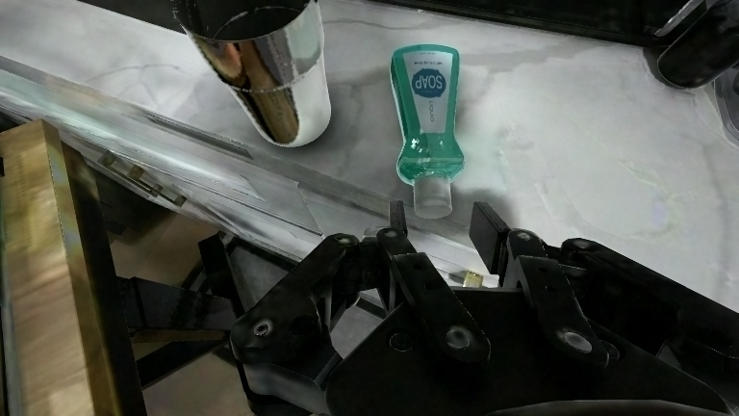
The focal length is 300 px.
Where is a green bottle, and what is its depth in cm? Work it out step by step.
Position in the image: (423, 67)
Edges: (398, 115), (455, 112)
Size in the image = √((455 − 398)² + (115 − 112)²) = 57 px
Actual size ≈ 3.8 cm
Distance from the camera = focal length × actual size / size in the image = 300 × 3.8 / 57 = 20.0 cm
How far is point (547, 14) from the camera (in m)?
0.264
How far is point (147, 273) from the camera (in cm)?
114.5
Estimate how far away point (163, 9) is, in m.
0.648
